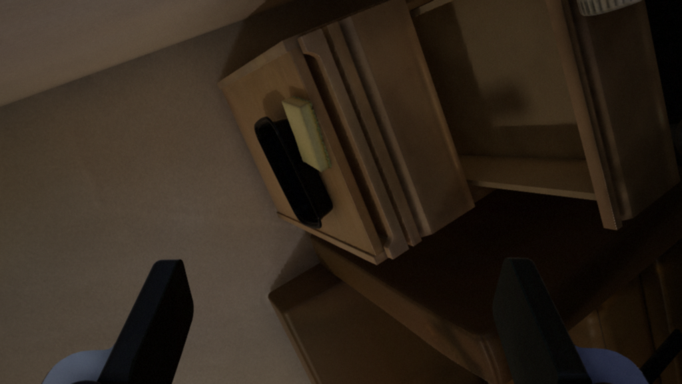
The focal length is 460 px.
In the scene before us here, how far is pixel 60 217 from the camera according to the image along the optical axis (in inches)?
41.30

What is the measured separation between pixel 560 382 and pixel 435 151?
0.712m

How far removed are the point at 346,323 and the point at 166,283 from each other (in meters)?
1.154

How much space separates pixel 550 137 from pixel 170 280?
30.97 inches

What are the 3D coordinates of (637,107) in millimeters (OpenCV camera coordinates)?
(380, -108, 590)

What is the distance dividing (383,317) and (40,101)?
3.193ft

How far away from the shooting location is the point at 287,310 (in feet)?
3.861

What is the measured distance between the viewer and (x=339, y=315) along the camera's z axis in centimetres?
121.1

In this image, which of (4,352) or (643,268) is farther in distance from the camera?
(4,352)

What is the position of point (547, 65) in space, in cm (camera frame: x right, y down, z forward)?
(32.4, -19.8, 72.1)

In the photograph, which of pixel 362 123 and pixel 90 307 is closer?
pixel 362 123

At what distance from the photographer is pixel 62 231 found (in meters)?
1.054

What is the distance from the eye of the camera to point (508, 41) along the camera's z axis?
30.00 inches

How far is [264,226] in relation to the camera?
4.150ft

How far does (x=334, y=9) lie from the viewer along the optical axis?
1.263 metres

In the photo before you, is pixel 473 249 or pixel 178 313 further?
pixel 473 249

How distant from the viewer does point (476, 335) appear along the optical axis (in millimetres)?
688
